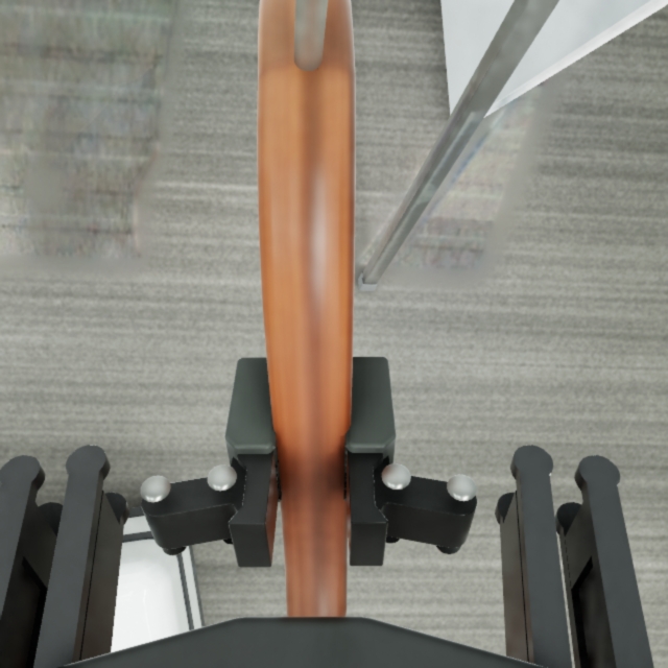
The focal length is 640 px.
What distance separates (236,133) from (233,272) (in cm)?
25.4

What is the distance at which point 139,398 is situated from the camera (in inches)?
48.37

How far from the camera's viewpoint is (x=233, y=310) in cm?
121.7

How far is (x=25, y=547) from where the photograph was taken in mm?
96

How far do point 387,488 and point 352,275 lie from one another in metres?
0.04

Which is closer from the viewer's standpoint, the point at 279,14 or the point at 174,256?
the point at 279,14

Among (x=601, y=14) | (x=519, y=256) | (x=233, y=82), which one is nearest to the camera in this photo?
(x=601, y=14)

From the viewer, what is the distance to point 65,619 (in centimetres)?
8.5

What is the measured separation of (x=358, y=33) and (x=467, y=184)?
13.19 inches

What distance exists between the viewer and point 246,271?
120.8 centimetres

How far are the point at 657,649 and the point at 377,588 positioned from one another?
632mm

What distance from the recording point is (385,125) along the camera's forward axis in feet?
3.89

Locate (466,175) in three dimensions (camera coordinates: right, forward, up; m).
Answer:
(0.248, 1.210, 0.297)

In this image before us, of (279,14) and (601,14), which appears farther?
(601,14)

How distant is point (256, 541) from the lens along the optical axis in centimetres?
10.0

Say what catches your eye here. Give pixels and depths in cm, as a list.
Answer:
- brown wooden hanger (315,68): 8.1 cm
- metal clothes rack (509,52): 59.2 cm

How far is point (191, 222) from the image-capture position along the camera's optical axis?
118.8cm

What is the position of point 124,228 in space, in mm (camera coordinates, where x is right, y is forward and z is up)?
(-384, 1181, 194)
